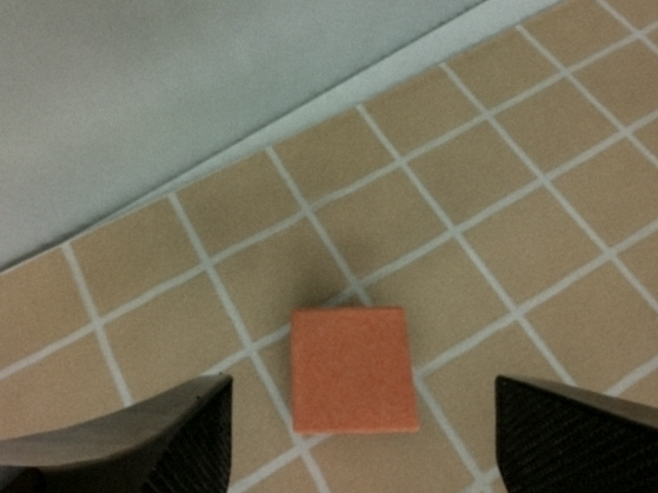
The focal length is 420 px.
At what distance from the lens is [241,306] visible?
15.9 centimetres

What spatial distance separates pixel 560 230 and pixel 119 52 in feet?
0.58

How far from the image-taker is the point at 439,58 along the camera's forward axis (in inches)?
8.35

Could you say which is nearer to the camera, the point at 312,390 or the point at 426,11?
the point at 312,390

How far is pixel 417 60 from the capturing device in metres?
0.21

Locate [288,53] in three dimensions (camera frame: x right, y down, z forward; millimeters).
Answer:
(-18, -81, 172)

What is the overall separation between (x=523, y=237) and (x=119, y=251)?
164 mm

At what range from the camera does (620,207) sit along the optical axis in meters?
0.18

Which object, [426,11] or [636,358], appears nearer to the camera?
[636,358]

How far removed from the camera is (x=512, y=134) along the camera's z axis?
0.19 metres

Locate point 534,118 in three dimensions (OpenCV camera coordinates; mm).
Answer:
(91, -58, 194)

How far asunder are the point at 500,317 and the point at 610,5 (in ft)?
0.58

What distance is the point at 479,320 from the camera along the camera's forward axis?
16.3 centimetres

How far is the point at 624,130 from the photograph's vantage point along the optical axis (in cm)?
19.5

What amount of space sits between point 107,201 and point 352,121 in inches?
4.53

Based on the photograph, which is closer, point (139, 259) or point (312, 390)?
point (312, 390)

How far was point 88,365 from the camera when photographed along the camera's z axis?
14.8cm
